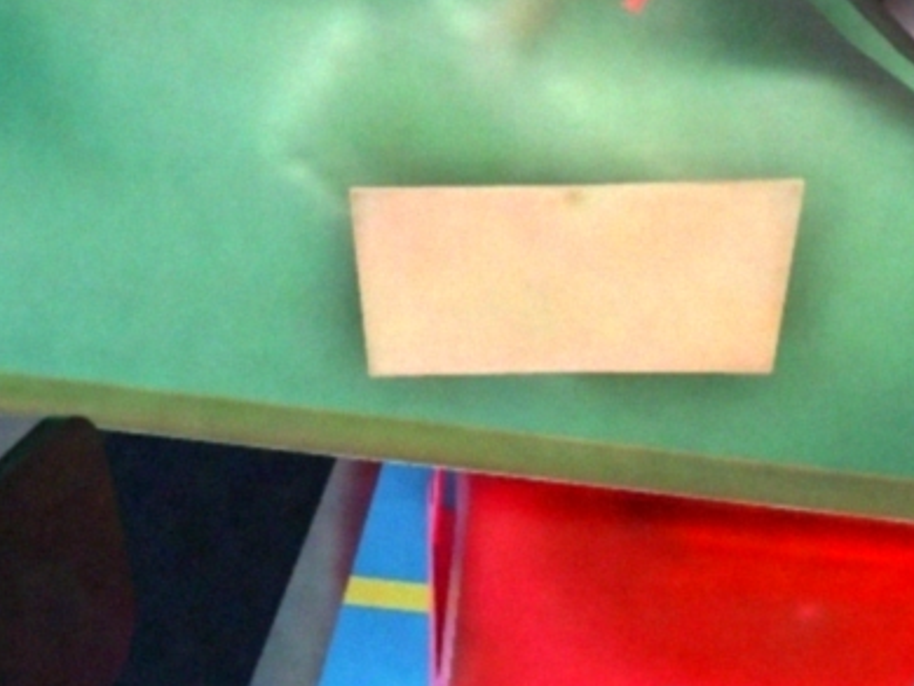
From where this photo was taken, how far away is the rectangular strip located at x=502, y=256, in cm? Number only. 10.8
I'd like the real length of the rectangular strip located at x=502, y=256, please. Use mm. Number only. 51
